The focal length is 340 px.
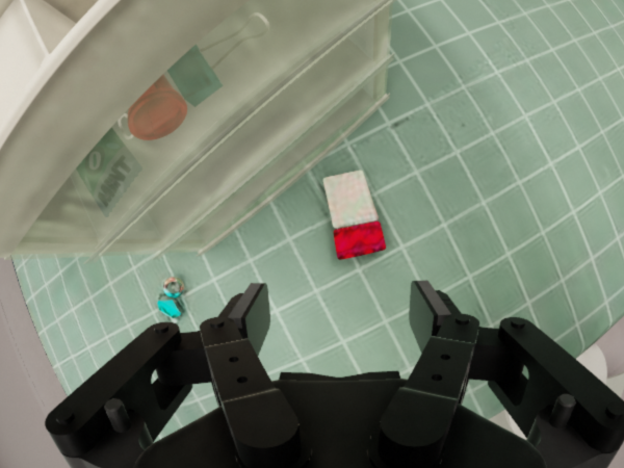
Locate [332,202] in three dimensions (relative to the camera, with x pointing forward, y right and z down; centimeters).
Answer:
(26.0, 1.6, -2.4)

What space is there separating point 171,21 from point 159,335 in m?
0.09

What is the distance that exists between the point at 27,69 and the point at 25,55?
0.037 feet

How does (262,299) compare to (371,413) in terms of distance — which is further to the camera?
(262,299)

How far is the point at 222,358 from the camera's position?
0.08m

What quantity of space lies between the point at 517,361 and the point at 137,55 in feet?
0.48

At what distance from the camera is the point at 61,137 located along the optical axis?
8.0cm

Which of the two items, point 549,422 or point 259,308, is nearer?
point 549,422

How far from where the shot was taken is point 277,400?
0.198ft

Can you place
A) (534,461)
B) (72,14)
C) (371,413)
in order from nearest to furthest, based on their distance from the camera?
1. (534,461)
2. (371,413)
3. (72,14)

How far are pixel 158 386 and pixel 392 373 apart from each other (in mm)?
78

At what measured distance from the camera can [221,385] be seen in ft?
0.23

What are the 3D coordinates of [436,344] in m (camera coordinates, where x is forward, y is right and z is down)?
(0.081, 0.032, 0.029)

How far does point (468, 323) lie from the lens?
3.88 inches

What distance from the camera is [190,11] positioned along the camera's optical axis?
0.08 meters

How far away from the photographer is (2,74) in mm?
105

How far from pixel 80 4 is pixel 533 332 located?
198 millimetres

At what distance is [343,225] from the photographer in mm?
259

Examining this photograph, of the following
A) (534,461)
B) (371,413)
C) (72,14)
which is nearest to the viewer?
(534,461)

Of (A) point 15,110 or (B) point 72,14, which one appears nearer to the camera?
(A) point 15,110

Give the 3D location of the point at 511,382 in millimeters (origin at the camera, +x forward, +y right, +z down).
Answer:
(93, 66, 50)

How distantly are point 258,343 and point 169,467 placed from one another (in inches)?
3.13

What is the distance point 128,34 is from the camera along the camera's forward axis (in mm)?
69
